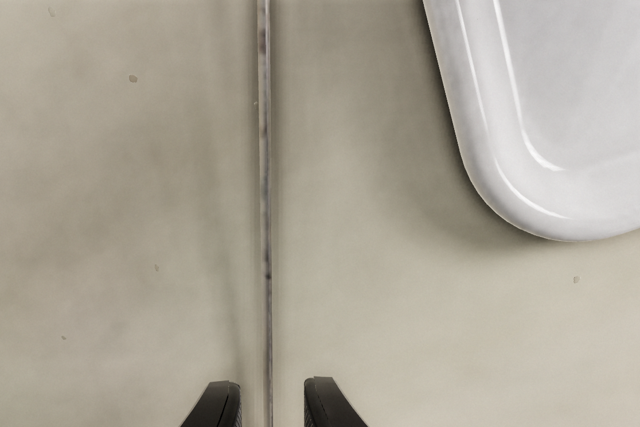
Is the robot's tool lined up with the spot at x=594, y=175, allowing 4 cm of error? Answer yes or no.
No.
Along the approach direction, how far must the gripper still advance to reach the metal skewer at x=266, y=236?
The metal skewer at x=266, y=236 is 0.026 m ahead.
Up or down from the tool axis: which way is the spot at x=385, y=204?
It's up in the gripper's frame.
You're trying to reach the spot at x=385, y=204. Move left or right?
For the spot at x=385, y=204, it's right.
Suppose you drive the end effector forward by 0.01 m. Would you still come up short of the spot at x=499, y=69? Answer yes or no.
Yes.
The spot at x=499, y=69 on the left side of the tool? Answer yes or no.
No.
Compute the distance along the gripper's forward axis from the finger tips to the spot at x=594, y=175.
The spot at x=594, y=175 is 0.029 m ahead.
